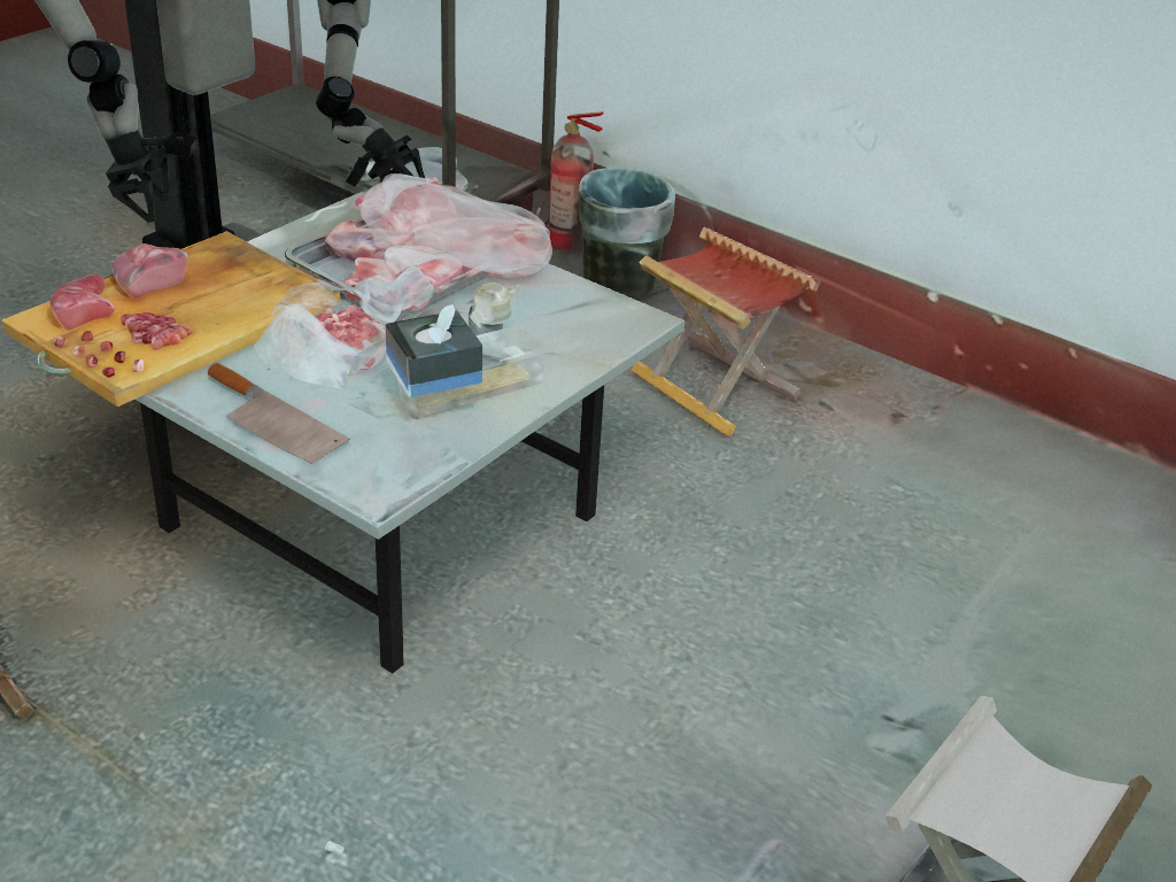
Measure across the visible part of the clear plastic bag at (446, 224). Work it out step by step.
True size ≈ 34.1 cm
Endpoints: (368, 226), (543, 222)
Size in pixels = √((543 − 368)² + (226 − 222)²) = 175 px
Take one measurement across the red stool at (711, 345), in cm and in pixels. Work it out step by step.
True size ≈ 37.5 cm
Endpoints: (683, 406), (756, 250)
Size in pixels = √((756 − 683)² + (406 − 250)²) = 172 px
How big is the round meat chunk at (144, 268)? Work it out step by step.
True size ≈ 13.1 cm
Endpoints: (116, 279), (187, 254)
Size in pixels = √((187 − 116)² + (279 − 254)²) = 75 px
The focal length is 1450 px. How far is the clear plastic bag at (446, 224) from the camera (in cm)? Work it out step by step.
Depth = focal length × true size ÷ size in pixels = 1450 × 34.1 ÷ 175 = 282.5 cm
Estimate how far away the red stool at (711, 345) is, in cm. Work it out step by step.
Depth = focal length × true size ÷ size in pixels = 1450 × 37.5 ÷ 172 = 316.1 cm
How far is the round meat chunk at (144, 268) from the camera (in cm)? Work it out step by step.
Depth = focal length × true size ÷ size in pixels = 1450 × 13.1 ÷ 75 = 253.3 cm
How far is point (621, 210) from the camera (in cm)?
338.6
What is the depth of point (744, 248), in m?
3.180
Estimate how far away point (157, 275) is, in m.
2.555
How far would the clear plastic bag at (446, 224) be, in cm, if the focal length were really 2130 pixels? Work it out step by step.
Depth = focal length × true size ÷ size in pixels = 2130 × 34.1 ÷ 175 = 415.0 cm
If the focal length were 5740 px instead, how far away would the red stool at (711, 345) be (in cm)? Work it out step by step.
Depth = focal length × true size ÷ size in pixels = 5740 × 37.5 ÷ 172 = 1251.5 cm
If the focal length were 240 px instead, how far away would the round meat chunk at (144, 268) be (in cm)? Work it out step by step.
Depth = focal length × true size ÷ size in pixels = 240 × 13.1 ÷ 75 = 41.9 cm
